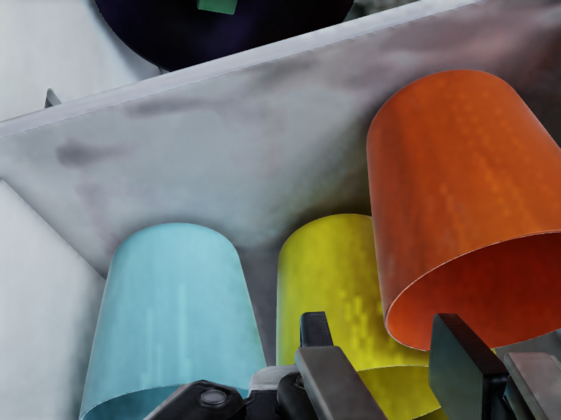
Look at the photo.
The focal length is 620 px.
**Compute the depth of point (x=24, y=309) in camera coordinates. Answer in a sentence.**
It's about 9.4 inches away.

**For point (x=166, y=359) and point (x=303, y=18), which is farther from the camera? Answer in a sentence.**
Point (x=303, y=18) is the more distant one.

**Please tell me the depth of point (x=198, y=241) as seen from the camera. Answer in a sentence.**
It's 10.6 inches away.

**dist point (x=303, y=18) to point (x=24, y=309)? Tell me briefly.**
About 11.7 inches apart.

**Tell me how far it is between point (x=346, y=330) and point (x=198, y=241). Tell me briefly.**
3.0 inches

